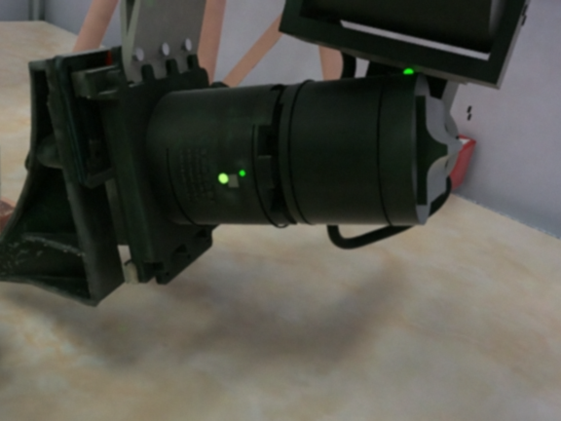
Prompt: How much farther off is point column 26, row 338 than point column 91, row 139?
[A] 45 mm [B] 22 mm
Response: A

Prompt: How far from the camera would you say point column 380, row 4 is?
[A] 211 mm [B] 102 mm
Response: A

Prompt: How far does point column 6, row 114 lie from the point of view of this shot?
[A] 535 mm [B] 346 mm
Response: A

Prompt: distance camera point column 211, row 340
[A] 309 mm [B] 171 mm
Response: A

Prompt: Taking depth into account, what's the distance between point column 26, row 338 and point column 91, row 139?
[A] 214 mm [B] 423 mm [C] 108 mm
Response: C

